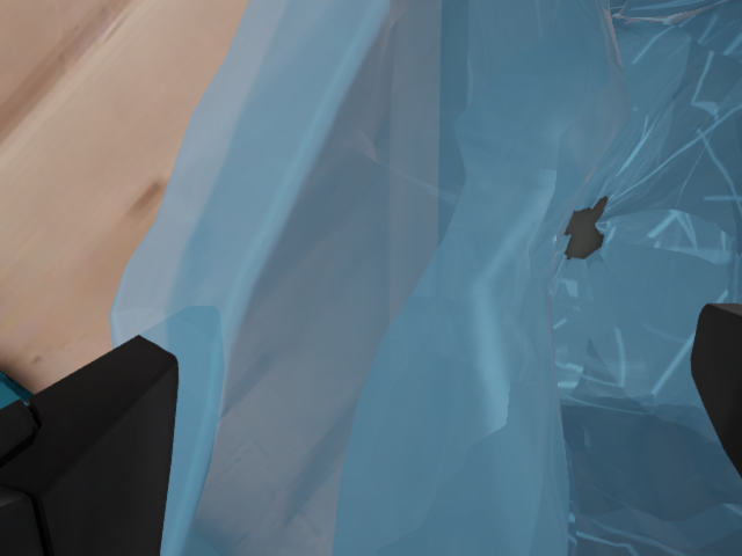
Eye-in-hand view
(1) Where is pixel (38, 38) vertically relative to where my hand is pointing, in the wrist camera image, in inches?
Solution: Up 0.4 inches.
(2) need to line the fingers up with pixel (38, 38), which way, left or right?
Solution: Left.
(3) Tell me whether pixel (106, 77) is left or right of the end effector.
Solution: Left.
